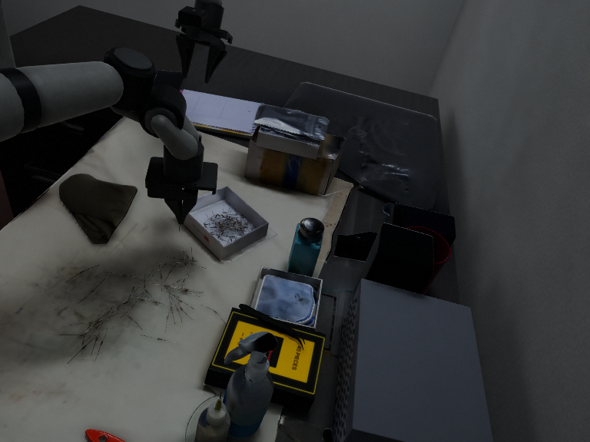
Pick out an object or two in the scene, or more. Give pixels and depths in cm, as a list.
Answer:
- black upright block [407,249]: 67.5 cm
- cardboard box [258,170]: 97.0 cm
- white open box tray [202,232]: 81.0 cm
- clear spray bottle [256,392]: 52.5 cm
- small open box [309,282]: 76.8 cm

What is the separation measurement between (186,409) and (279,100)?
2.982ft

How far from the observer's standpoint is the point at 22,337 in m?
0.629

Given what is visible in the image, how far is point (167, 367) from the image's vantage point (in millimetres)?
634

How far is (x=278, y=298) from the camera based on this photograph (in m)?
0.725

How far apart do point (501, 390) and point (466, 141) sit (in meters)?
0.746

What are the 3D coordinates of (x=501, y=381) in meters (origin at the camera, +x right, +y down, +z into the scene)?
(0.301, 0.235, 0.678)

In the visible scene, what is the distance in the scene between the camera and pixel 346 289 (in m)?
0.807

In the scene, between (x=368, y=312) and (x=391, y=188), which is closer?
(x=368, y=312)

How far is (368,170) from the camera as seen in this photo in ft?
3.478

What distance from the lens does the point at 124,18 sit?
1533 millimetres

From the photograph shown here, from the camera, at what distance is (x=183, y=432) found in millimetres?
574

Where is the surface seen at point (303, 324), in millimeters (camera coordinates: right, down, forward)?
(13, 154, 687)

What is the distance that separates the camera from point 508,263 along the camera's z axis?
769 mm

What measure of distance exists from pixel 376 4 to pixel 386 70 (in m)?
0.296

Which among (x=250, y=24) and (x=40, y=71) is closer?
(x=40, y=71)

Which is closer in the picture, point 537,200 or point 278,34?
point 537,200

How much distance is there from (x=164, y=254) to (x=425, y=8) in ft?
5.596
